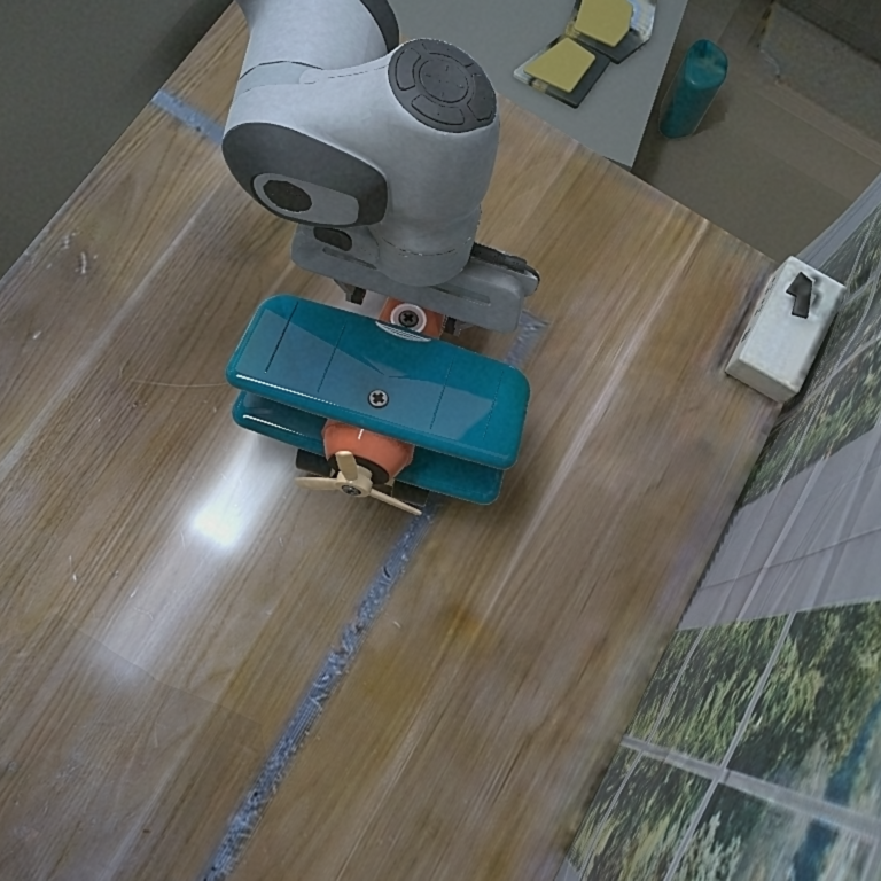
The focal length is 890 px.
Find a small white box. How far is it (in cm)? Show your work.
Pixel: (804, 296)
Edge pixels: (757, 391), (817, 270)
Apparent size = sqrt((817 - 757)^2 + (391 - 270)^2) = 135 px
Physical size: about 14.5 cm
Distance = focal length * physical size / apparent size = 890 * 14.5 / 135 = 95.6 cm
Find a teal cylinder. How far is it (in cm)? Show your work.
Pixel: (677, 104)
Edge pixels: (669, 138), (715, 45)
Apparent size = sqrt((715 - 669)^2 + (138 - 45)^2) = 104 px
Physical size: about 21.9 cm
Distance = focal length * physical size / apparent size = 890 * 21.9 / 104 = 187.4 cm
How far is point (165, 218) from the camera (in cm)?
89.8
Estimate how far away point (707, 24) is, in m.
2.122
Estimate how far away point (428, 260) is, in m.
0.660
